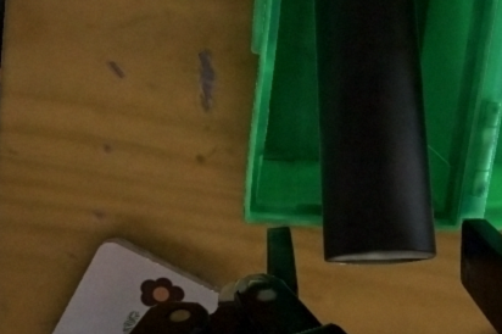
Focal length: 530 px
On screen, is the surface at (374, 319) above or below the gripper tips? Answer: Below.
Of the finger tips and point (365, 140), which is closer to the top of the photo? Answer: Point (365, 140).
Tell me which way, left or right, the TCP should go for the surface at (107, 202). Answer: left
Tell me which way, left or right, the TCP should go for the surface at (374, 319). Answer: right
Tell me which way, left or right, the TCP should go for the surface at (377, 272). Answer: right
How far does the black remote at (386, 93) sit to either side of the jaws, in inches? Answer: 0.3 to the right
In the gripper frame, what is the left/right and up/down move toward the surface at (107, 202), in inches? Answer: 4.1 to the left, then 0.5 down
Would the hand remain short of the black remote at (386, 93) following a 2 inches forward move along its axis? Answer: No.
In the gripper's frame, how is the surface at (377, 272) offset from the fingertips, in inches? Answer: 0.8 to the right, then 1.9 down, then 3.1 forward
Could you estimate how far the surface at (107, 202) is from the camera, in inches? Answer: 9.5
